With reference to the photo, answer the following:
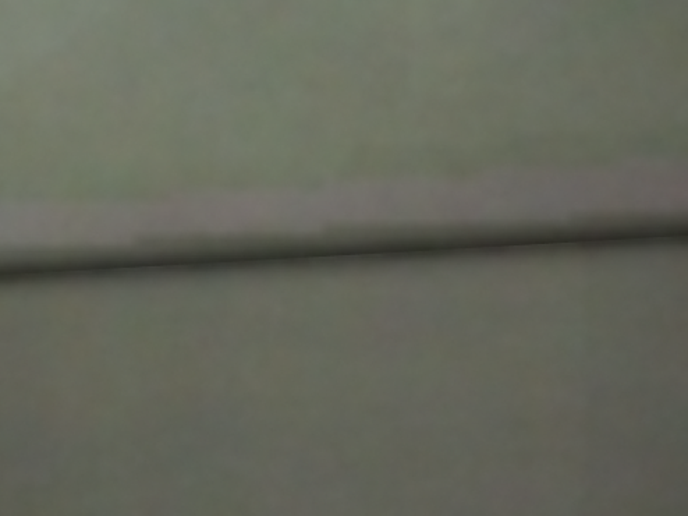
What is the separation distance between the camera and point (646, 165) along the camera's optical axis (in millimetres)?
515

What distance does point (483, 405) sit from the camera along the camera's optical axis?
49.7 centimetres

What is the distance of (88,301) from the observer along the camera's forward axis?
0.513 m

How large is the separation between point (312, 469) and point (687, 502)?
1.33 inches

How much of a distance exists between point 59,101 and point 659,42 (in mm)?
56

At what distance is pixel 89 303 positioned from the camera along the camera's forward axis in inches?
20.17

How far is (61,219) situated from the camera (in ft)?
1.687

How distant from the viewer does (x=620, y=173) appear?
51.6cm

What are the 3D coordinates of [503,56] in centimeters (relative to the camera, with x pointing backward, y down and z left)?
(-50.9, -1.9, -1.5)

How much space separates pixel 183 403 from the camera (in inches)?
19.63

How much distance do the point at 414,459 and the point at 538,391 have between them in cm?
1.5

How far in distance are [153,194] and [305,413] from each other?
1.17 inches

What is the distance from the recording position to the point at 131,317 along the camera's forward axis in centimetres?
51.0

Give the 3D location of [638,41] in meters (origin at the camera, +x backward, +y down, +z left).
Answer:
(-0.509, -0.020, -0.027)

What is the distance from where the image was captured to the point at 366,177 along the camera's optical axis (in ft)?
1.687

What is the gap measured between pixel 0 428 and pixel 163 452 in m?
0.015

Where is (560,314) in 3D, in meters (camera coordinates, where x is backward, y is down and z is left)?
(-0.509, 0.005, -0.020)

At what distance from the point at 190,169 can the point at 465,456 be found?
0.042 meters
